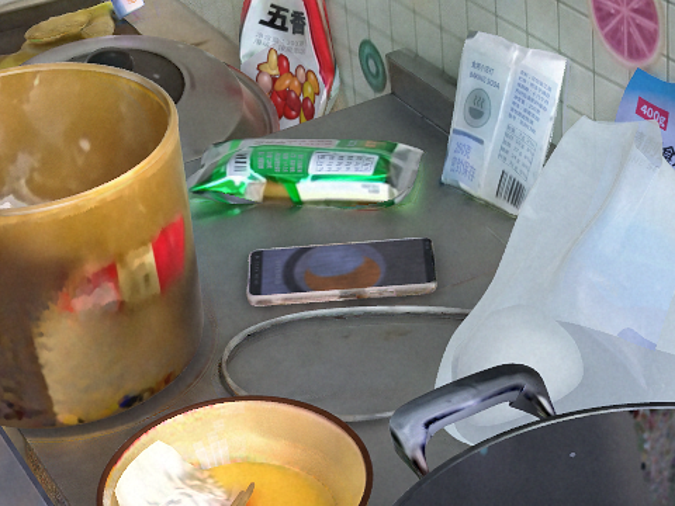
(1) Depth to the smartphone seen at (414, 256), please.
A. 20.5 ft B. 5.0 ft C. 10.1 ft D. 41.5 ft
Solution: B
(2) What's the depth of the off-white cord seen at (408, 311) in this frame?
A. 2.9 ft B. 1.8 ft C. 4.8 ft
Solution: C
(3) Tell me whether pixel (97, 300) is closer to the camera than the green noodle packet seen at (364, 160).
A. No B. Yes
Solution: B
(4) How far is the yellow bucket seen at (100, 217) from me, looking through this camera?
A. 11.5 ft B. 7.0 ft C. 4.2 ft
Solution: C
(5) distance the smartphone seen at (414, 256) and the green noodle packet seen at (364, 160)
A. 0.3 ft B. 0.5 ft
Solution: B
